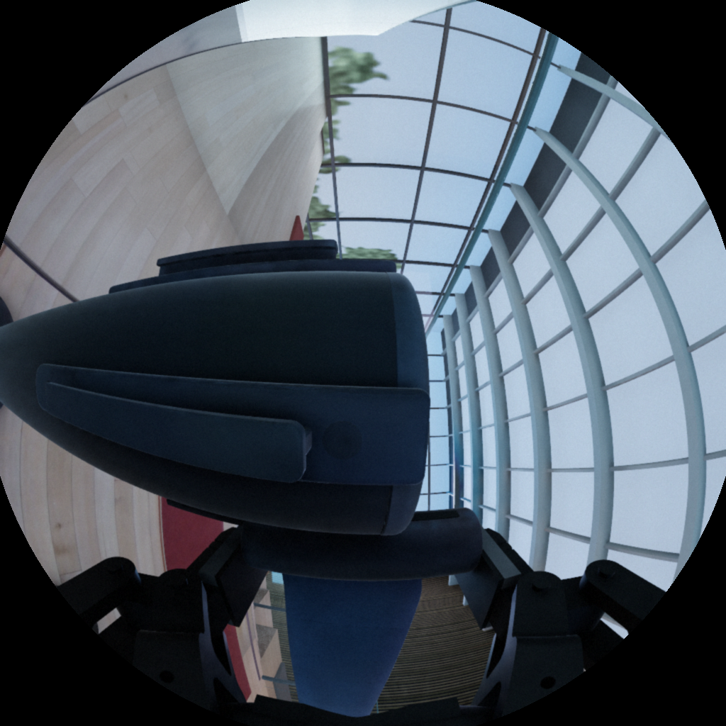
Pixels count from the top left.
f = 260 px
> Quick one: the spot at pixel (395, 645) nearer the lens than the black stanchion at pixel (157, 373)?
No
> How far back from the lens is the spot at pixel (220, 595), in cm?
Roughly 4.1 cm
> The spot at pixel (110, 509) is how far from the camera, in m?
Roughly 0.511 m
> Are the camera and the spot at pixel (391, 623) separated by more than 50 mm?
Yes
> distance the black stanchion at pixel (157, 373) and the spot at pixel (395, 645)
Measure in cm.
Roughly 12.6 cm
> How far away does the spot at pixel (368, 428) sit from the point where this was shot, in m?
Roughly 0.030 m
